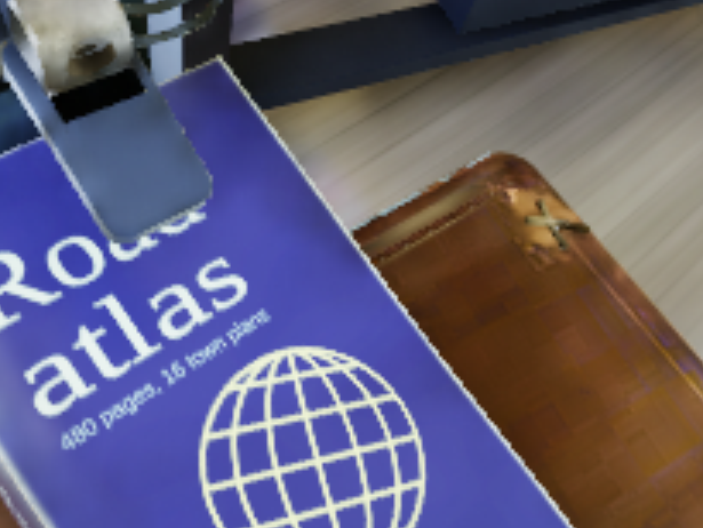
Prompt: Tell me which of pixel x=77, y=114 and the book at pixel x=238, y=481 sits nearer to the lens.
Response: Pixel x=77, y=114

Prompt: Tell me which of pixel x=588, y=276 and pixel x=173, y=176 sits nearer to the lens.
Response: Pixel x=173, y=176

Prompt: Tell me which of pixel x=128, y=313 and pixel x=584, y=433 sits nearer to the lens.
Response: Pixel x=128, y=313

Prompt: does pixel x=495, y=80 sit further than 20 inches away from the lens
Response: Yes

